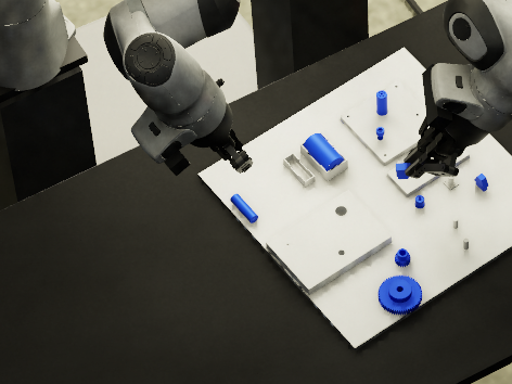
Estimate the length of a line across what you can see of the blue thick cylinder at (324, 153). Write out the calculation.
Physical size: about 6.0 cm
Endpoints: (308, 137), (336, 165)
Size in the image = sqrt((336 - 308)^2 + (165 - 137)^2) = 40 px
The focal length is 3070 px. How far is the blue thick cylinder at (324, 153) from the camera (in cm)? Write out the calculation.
Distance = focal length * physical size / size in the image = 3070 * 6.0 / 40 = 460.5 cm
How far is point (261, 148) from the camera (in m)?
4.54
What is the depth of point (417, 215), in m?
4.46
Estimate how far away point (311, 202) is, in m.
4.48
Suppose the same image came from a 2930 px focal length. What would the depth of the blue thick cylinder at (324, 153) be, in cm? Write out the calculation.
Distance = focal length * physical size / size in the image = 2930 * 6.0 / 40 = 439.5 cm
